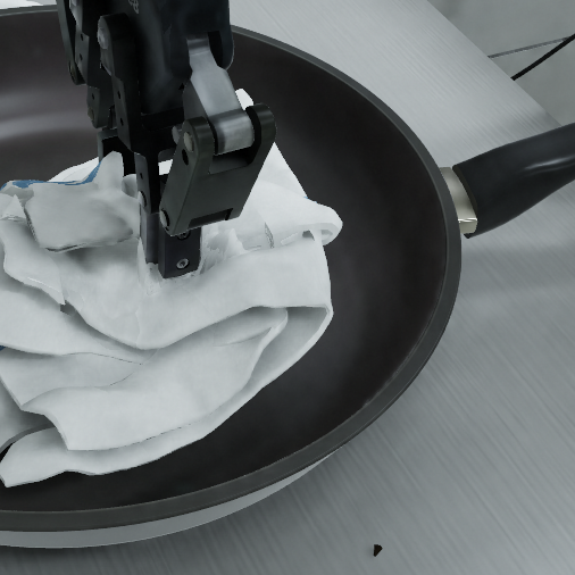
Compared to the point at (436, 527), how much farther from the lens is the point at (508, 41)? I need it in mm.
1028
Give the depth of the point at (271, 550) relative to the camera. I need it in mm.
383
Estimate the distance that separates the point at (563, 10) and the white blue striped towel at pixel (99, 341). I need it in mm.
1231
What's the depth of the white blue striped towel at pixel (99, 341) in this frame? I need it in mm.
375
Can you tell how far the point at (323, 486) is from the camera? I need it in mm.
404
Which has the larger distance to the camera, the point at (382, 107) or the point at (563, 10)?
point at (563, 10)
